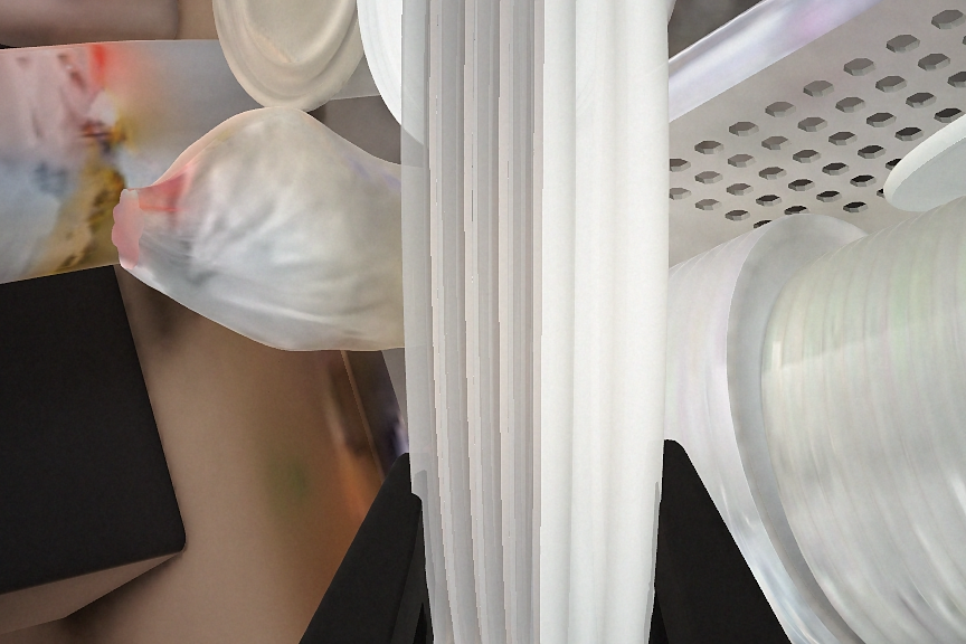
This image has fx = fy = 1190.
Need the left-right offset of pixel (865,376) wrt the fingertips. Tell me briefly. About 7.5 cm right.
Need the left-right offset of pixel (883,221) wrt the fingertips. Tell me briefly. About 11.0 cm right.
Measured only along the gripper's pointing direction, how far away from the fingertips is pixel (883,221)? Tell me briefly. 21.0 cm from the fingertips.
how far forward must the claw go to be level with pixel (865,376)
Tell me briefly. Around 10.3 cm to go.
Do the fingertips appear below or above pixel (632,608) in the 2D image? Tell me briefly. In the 2D image, the fingertips are above pixel (632,608).
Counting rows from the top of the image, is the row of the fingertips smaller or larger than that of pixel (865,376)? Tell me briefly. The row number is larger for the fingertips.
